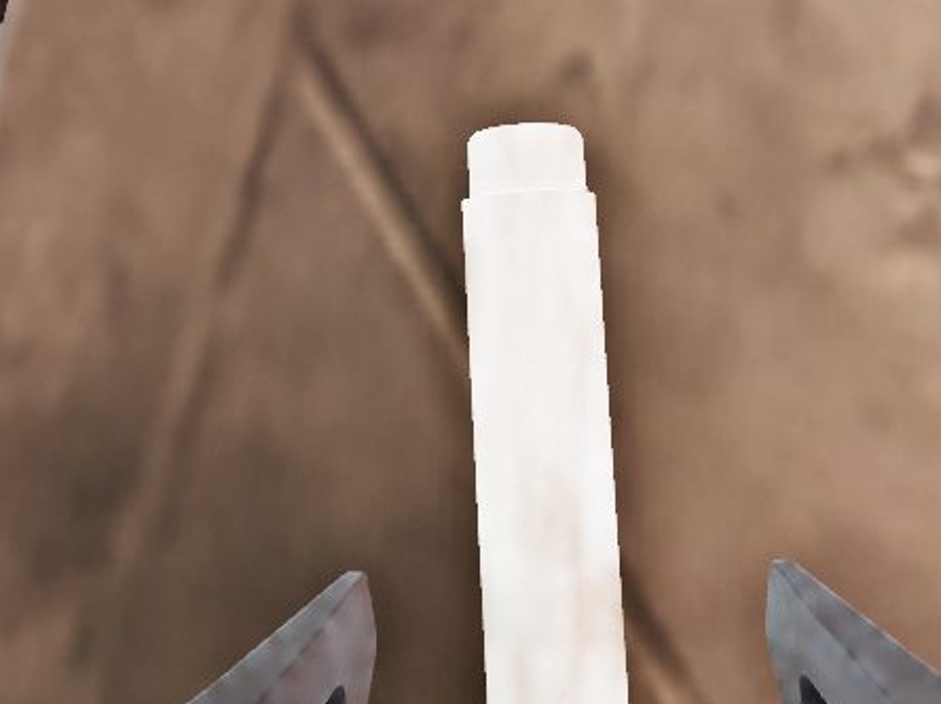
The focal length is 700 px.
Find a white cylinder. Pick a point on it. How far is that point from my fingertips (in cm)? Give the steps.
Where the fingertips would meet: at (567, 599), depth ≈ 10.6 cm
White cylinder: at (514, 233), depth ≈ 10.7 cm
Forward = object depth - fingertip depth = 10.7 - 10.6 = 0.1 cm
Right of the fingertips ≈ -0.8 cm
Down from the fingertips ≈ -5.5 cm
Distance = √(forward² + right² + down²) = √(0.1² + (-0.8)² + (-5.5)²) = 5.6 cm
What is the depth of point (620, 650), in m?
0.11
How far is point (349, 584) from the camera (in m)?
0.10
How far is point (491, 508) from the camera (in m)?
0.11
